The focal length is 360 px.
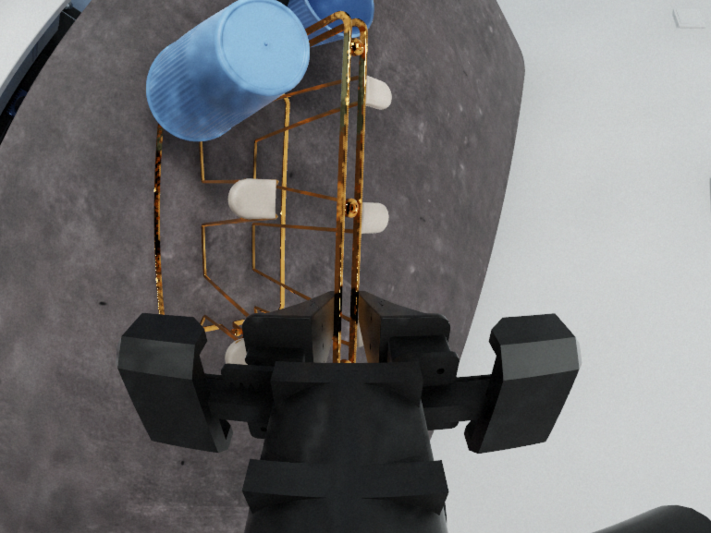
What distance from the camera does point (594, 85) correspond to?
692mm

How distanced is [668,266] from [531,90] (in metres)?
0.585

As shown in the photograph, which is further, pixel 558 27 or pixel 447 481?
pixel 558 27

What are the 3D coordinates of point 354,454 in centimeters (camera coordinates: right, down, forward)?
(0.0, 4.8, 8.4)

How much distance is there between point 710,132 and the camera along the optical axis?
47.2 centimetres

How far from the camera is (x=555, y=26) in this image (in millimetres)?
811

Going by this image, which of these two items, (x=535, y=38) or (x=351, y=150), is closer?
(x=351, y=150)

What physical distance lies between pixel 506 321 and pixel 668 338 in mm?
613

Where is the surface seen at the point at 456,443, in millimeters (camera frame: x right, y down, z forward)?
(207, 370, 671)

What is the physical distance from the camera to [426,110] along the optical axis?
1.691ft

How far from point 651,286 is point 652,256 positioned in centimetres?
6.0

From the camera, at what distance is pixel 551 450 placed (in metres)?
0.547

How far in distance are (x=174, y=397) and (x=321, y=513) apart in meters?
0.079

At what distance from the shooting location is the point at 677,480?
36.9 centimetres

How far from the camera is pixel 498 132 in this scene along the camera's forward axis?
72.0cm

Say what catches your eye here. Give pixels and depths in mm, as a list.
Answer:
- blue cup (221,84): 159 mm
- gold cup rack (246,205): 174 mm

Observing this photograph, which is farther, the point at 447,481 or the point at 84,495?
the point at 447,481

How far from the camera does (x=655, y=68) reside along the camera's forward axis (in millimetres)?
582
